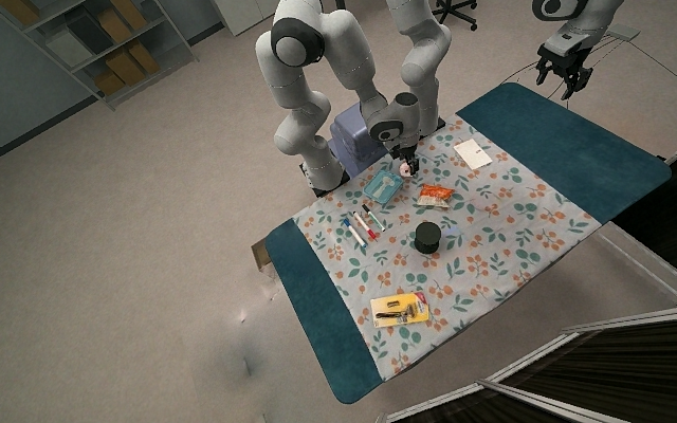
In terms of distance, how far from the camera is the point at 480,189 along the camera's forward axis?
105.8 cm

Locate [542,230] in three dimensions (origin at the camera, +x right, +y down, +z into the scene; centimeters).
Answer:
(70.7, 6.4, 94.1)

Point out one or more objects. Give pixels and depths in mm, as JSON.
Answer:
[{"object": "blue lid", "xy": [386, 179], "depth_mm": 1122}, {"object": "white card", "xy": [475, 153], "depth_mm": 1134}, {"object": "floral tablecloth", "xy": [525, 215], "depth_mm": 977}, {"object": "black pen holder", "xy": [430, 241], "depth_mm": 908}, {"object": "yellow razor package", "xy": [382, 307], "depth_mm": 932}]

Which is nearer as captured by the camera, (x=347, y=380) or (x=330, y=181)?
(x=347, y=380)

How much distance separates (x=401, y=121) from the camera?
2.845 feet

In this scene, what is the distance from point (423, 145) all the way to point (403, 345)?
0.822 m

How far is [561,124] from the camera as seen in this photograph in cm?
111.6

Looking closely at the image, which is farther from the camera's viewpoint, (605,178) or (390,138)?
(605,178)

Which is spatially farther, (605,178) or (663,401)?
(605,178)

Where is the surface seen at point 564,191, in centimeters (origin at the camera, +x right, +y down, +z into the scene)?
(82.1, -7.1, 98.6)

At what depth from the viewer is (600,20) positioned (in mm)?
637

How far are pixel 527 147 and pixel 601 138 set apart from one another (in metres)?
0.259

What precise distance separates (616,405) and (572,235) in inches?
21.05

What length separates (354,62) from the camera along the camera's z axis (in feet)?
2.193

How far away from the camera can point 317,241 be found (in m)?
1.107

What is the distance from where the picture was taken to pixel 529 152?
1088 millimetres

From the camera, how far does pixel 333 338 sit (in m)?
0.925

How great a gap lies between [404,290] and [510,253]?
1.252 ft
